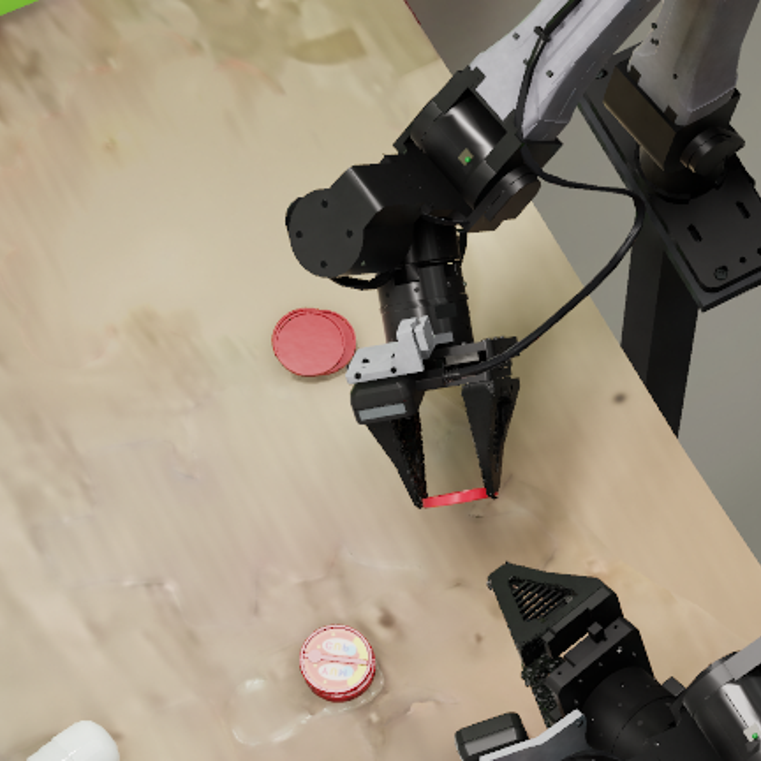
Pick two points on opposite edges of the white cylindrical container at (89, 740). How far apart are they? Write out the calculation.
True span ≈ 3.9 cm
Opposite edges: (55, 740), (114, 740)
Span in the image = 114 − 55 = 59 px
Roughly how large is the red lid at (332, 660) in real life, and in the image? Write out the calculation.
True span ≈ 4.9 cm
Opposite edges: (303, 676), (367, 643)
Span in the image = √((367 − 303)² + (676 − 643)²) = 72 px
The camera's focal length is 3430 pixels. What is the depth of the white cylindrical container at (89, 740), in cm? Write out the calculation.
Depth = focal length × true span / span in the image = 3430 × 3.9 / 59 = 226.7 cm
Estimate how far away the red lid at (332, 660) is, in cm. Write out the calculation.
Depth = focal length × true span / span in the image = 3430 × 4.9 / 72 = 233.4 cm
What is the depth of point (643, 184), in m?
2.488
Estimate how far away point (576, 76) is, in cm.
217.0
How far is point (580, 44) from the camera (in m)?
2.149
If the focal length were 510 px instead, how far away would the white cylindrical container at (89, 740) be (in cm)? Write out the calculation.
Depth = focal length × true span / span in the image = 510 × 3.9 / 59 = 33.7 cm
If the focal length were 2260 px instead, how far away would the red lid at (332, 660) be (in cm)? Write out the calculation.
Depth = focal length × true span / span in the image = 2260 × 4.9 / 72 = 153.8 cm
